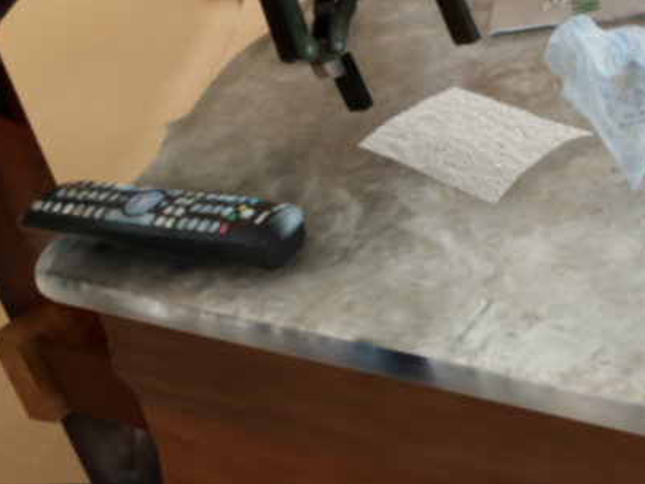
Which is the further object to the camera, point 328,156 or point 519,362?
point 328,156

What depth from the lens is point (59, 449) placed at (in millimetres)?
1531

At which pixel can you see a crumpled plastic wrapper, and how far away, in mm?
[623, 72], 768 mm

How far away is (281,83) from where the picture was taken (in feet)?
3.077

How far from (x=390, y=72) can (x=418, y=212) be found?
0.180 m

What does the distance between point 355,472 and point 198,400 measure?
0.394ft

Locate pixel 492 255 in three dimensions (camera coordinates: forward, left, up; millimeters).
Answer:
(712, -93, -7)

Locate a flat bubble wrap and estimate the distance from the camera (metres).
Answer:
[480, 163], 0.768 metres

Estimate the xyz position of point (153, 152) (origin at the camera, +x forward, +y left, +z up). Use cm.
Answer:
(206.4, 27.1, 14.4)

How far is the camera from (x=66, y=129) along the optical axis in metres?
2.205

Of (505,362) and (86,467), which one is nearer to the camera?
(505,362)

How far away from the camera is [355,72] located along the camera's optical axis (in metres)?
0.784

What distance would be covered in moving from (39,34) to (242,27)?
0.478m

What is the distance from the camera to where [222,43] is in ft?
7.703

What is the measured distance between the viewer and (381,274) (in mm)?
722

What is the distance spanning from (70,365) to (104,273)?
249mm

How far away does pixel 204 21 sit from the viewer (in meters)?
2.453

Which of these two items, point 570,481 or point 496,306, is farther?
point 570,481

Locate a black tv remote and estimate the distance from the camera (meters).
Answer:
[69, 210], 0.823 meters

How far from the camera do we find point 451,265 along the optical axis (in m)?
0.714
